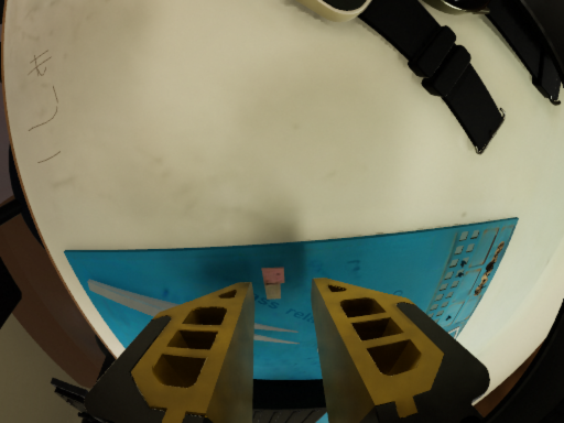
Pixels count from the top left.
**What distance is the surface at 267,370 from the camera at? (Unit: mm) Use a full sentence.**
The distance between the camera and the surface at 267,370 comes out to 143 mm.

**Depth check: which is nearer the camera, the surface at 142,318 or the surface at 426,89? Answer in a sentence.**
Weighing the surface at 142,318 against the surface at 426,89 for camera distance, the nearer is the surface at 426,89.

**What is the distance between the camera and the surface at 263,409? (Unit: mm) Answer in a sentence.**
The camera is separated from the surface at 263,409 by 128 mm.

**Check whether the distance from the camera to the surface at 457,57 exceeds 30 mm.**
Yes

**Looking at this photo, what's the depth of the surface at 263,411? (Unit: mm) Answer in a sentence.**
The camera sees the surface at 263,411 at a depth of 130 mm.

